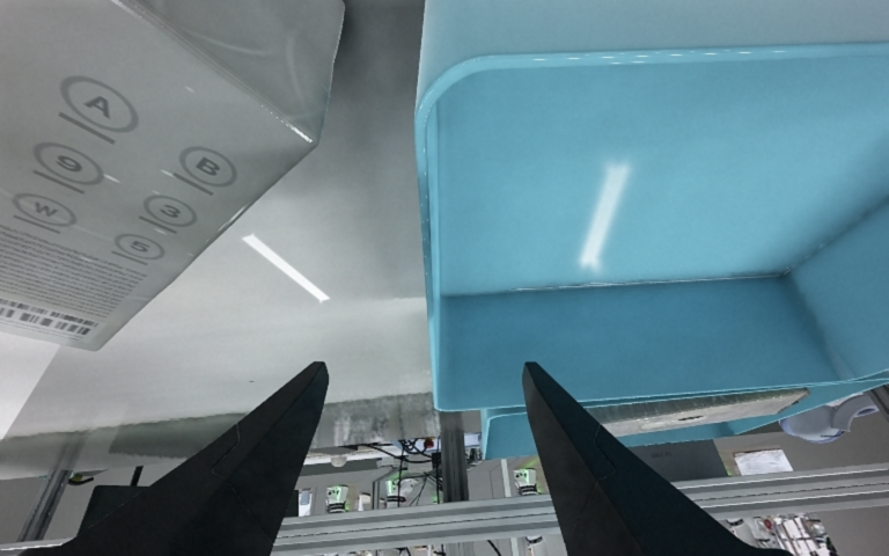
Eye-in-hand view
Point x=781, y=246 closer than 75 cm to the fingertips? Yes.
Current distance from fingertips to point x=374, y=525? Approx. 41.2 cm.
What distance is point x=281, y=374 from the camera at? Approx. 43.3 cm.
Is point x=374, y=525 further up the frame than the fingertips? No.
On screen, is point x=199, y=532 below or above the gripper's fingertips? Below.
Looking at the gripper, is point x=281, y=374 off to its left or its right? Left.
